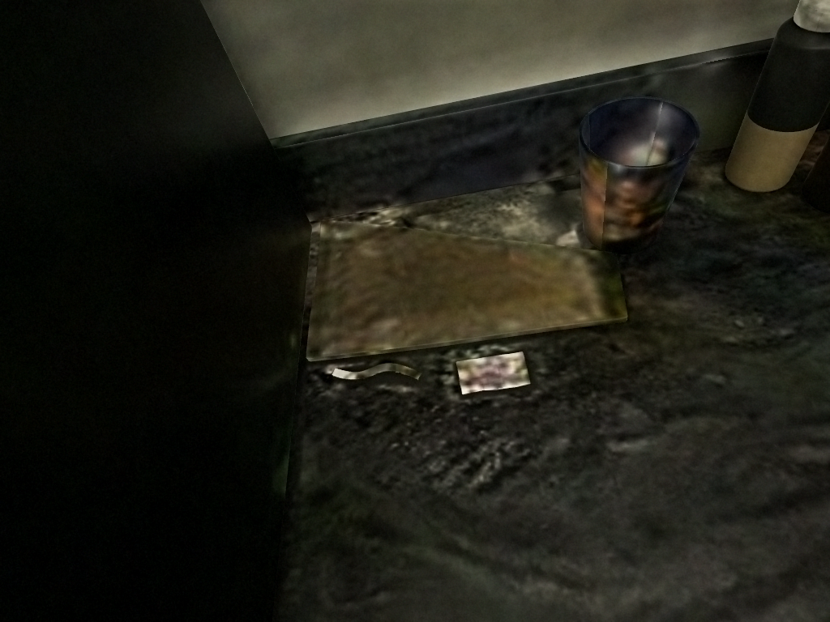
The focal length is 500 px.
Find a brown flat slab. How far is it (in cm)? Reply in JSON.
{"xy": [484, 282], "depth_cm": 46.3}
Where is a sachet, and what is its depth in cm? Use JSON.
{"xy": [505, 372], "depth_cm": 40.9}
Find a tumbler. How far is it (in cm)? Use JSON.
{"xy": [648, 139], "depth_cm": 43.4}
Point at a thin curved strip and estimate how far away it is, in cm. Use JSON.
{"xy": [412, 373], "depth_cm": 42.5}
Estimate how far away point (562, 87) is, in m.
0.46
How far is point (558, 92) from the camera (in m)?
0.45
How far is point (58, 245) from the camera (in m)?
0.20
